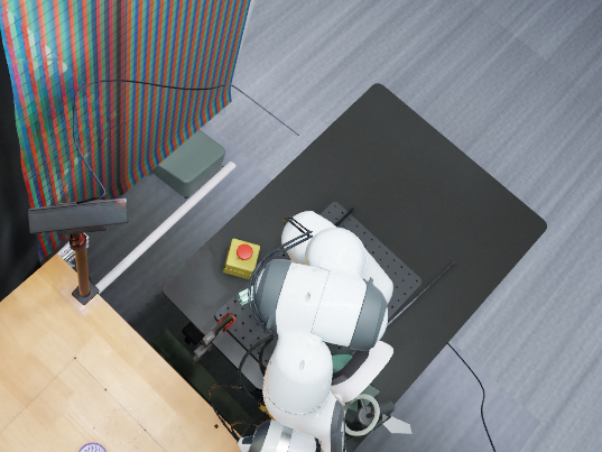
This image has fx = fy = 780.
From the camera, how far is the point at 538,397?
~2.93 meters

Hey, which is nearer the camera, the point at 285,330 or the point at 139,240?
the point at 285,330

For the point at 364,164 and the point at 91,358, which is farther from the camera?
the point at 364,164

Estimate the camera's range to the point at 407,273.
~2.04 meters

